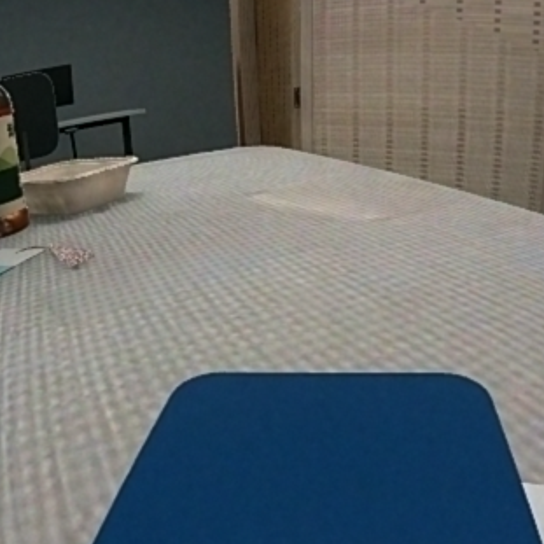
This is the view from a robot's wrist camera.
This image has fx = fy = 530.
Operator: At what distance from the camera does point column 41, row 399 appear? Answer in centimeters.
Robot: around 22.8 centimeters
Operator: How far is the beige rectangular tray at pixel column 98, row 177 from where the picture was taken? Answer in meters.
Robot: around 0.595 meters
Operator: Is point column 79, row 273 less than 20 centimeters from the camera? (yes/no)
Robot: no
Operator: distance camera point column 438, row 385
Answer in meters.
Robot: around 0.093 meters
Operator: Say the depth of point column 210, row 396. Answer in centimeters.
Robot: around 9.6 centimeters
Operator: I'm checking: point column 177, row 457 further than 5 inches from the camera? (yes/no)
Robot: no
